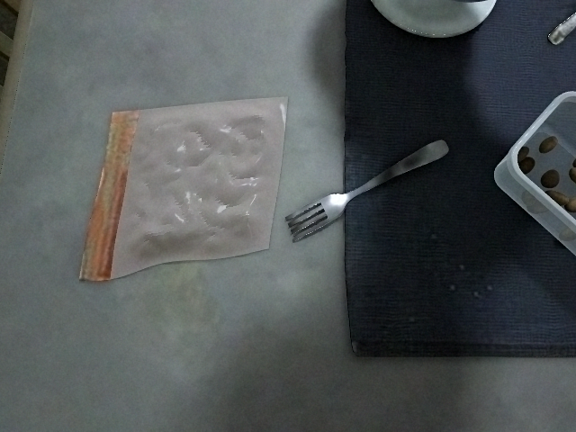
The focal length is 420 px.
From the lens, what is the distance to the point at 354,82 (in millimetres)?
398

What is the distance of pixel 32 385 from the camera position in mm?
333

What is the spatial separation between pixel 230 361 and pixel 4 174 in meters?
0.25

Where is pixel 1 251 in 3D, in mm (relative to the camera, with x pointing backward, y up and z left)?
(-352, -30, 239)

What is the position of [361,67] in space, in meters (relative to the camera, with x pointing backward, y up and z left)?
(-0.401, 0.144, -0.071)

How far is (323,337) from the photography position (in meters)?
0.35

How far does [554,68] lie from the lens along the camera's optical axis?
413mm

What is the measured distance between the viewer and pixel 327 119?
39.2 cm

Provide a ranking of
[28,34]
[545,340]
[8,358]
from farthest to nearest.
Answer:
[28,34] → [545,340] → [8,358]

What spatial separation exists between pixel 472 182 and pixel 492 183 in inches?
0.75

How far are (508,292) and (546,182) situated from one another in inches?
4.20

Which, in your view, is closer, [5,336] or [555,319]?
[5,336]

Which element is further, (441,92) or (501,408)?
(441,92)

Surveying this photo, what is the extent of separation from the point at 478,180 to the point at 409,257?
0.10 metres

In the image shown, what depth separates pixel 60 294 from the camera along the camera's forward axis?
34.8 cm

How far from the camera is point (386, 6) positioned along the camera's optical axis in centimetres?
40.5

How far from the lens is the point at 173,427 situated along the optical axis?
333mm
